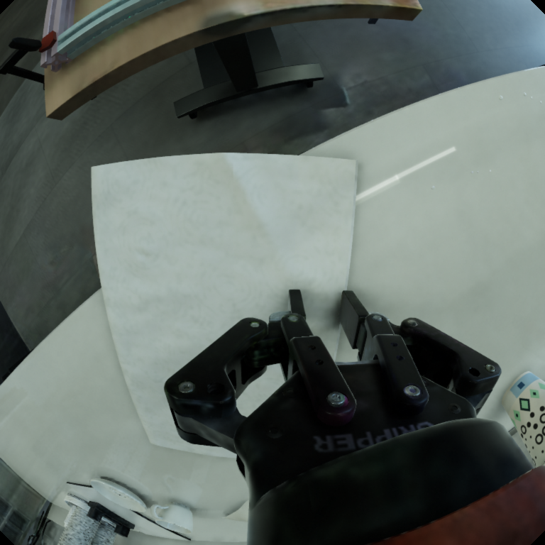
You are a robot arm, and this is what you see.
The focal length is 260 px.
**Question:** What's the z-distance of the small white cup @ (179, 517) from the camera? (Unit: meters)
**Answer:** 0.262

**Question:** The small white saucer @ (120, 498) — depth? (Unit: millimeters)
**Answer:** 312

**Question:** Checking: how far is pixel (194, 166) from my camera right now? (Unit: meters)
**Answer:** 0.144

